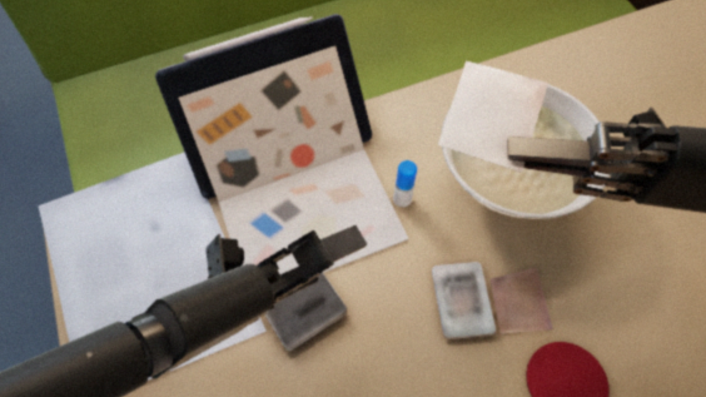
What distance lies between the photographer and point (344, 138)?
2.610 feet

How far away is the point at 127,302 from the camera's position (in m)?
0.697

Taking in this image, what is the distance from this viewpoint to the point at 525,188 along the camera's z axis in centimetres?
69.4

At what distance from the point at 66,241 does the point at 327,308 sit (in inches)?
14.08

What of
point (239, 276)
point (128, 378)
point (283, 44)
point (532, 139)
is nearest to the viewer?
point (128, 378)

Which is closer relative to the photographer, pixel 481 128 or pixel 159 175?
pixel 481 128

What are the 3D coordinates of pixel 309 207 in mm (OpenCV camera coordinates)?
(-58, 12, 763)

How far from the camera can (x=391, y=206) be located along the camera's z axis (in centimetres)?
76.7

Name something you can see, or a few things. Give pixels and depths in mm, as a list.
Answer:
- black tablet (260, 58): 732 mm
- white stylus (192, 56): 704 mm
- card (487, 120): 529 mm
- red round coaster (568, 377): 659 mm
- flat whitish box (462, 299): 697 mm
- flat pink rectangle (517, 304): 702 mm

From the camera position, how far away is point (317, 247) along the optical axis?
44.2cm

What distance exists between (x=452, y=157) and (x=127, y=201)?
17.28 inches

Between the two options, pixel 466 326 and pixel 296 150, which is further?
pixel 296 150

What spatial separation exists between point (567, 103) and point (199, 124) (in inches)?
18.68

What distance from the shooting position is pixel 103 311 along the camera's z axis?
0.691 metres

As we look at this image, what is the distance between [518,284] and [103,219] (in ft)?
1.797

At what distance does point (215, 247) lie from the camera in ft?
1.522

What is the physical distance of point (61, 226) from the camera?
0.748 meters

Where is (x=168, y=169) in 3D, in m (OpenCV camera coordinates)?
(-0.260, -0.041, 0.793)
